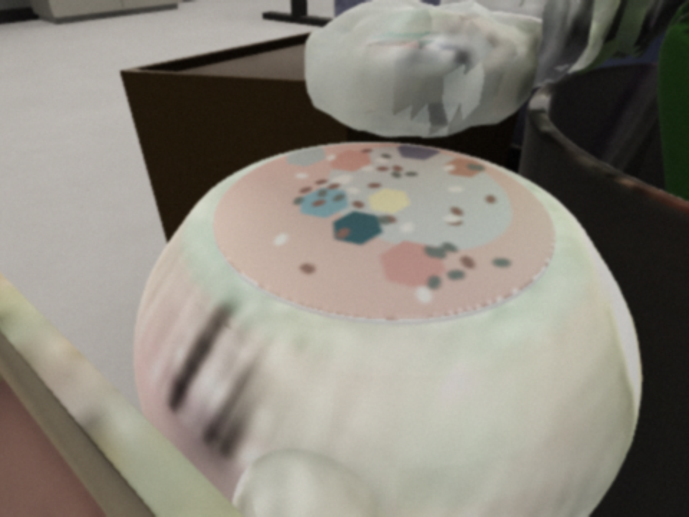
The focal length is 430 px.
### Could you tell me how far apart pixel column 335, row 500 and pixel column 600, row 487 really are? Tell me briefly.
6.6 centimetres or so.

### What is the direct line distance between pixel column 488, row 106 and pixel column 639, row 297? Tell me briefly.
Around 9.8 centimetres, point to point.

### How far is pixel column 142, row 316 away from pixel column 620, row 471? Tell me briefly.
Roughly 24.7 centimetres in a straight line.

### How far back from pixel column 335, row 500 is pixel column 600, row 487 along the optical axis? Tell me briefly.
Pixel column 600, row 487 is 2.5 centimetres farther back.

